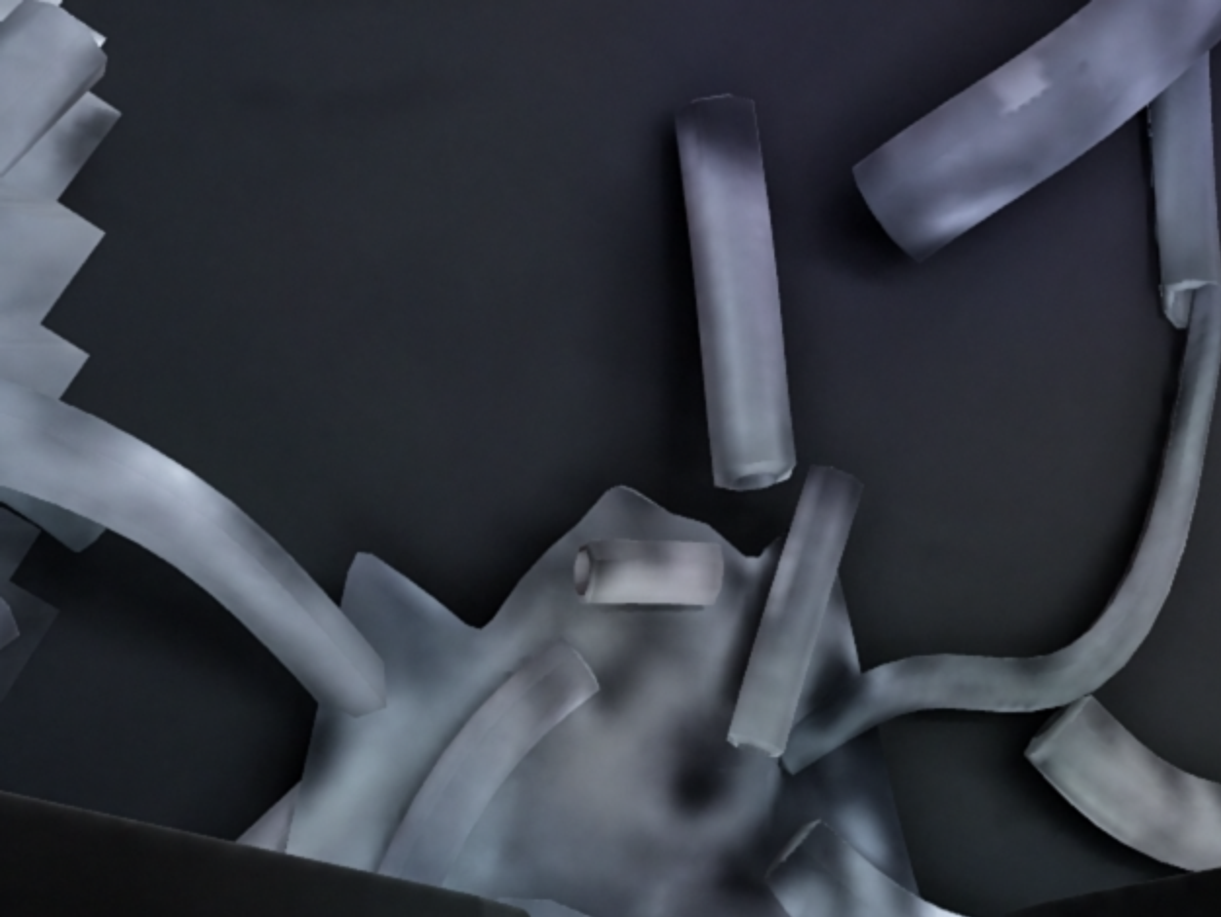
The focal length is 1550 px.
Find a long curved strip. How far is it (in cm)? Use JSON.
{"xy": [972, 160], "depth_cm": 16.3}
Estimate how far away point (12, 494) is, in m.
0.150
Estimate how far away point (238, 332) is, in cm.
16.6
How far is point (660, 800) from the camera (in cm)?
15.7
